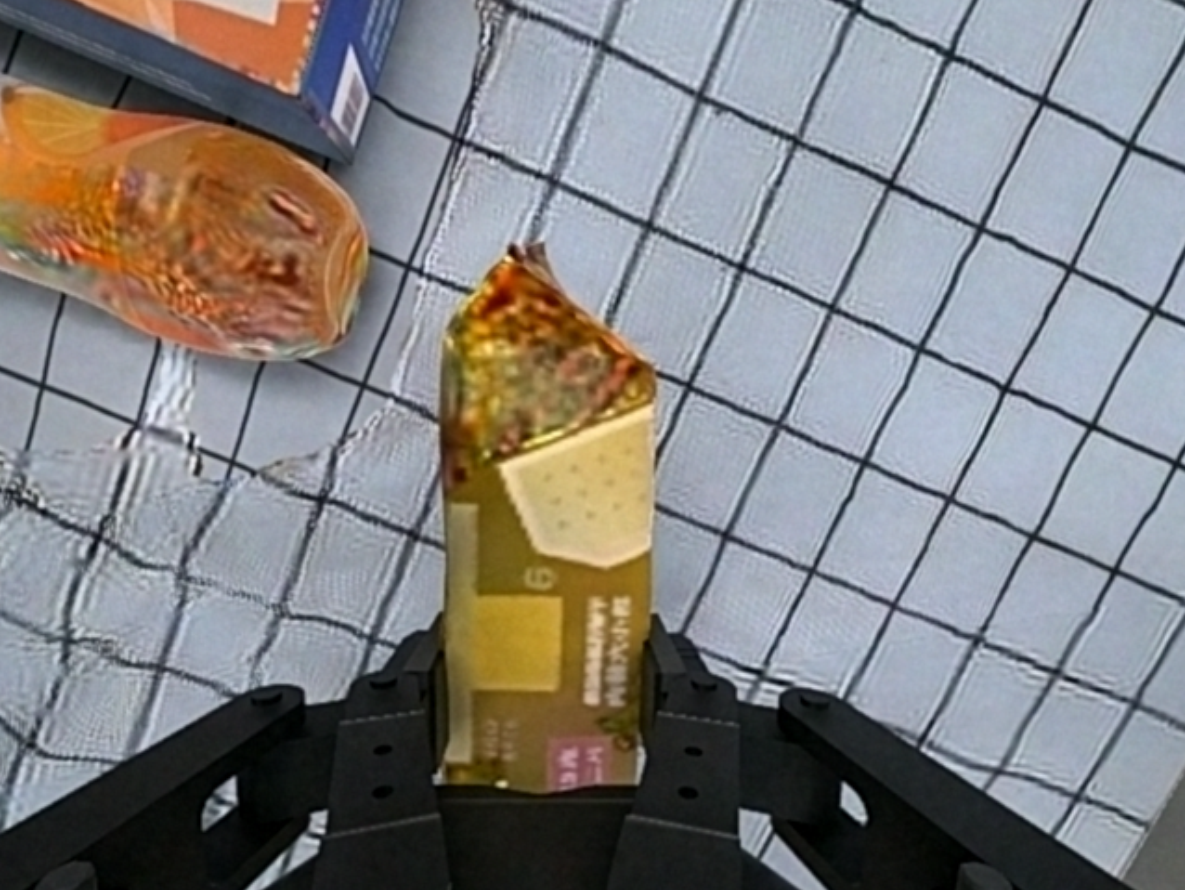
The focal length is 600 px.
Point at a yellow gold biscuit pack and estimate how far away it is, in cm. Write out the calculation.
Location: (561, 500)
Opposite edges: (443, 517), (653, 517)
Size in the image = 653 − 443 = 210 px
True size ≈ 4.4 cm
Depth = focal length × true size / size in the image = 600 × 4.4 / 210 = 12.6 cm
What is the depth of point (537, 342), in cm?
11.9
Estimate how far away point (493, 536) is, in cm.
12.3
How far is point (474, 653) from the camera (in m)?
0.125
